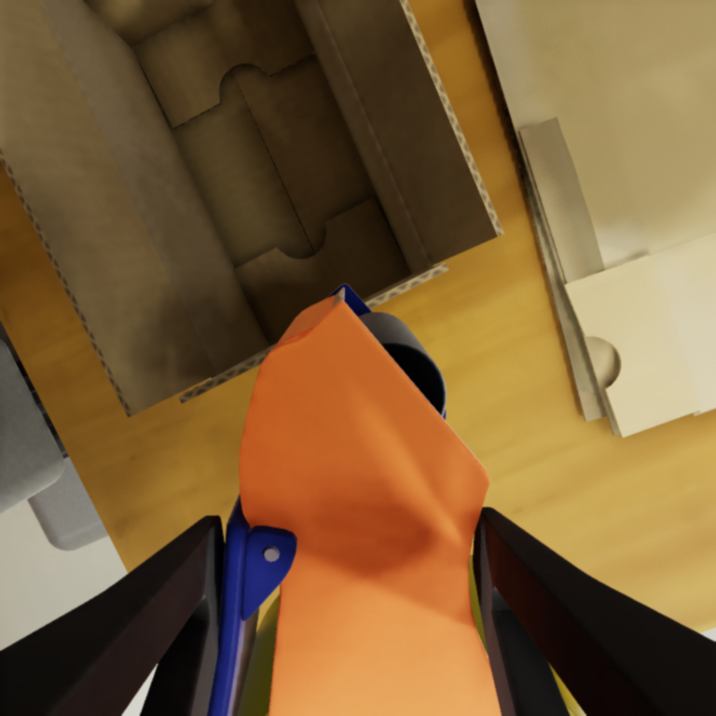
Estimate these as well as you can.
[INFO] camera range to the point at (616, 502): 0.379 m
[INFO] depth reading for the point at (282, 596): 0.105 m
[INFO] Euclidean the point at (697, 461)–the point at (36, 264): 0.435 m
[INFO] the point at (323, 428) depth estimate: 0.099 m
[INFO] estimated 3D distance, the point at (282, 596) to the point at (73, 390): 0.324 m
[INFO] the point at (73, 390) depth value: 0.380 m
